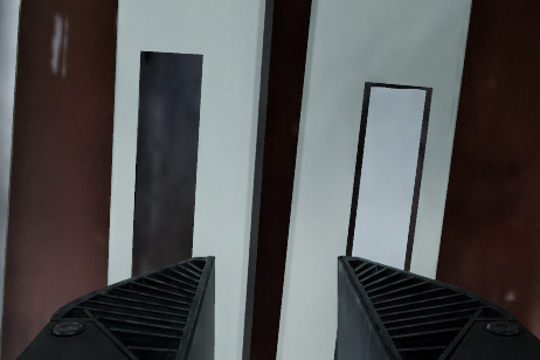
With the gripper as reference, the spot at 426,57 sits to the right.
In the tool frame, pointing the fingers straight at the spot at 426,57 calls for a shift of 3.9 centimeters right and 5.8 centimeters up.
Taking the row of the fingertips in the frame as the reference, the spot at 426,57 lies above it.
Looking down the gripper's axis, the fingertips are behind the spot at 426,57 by 2.5 centimeters.
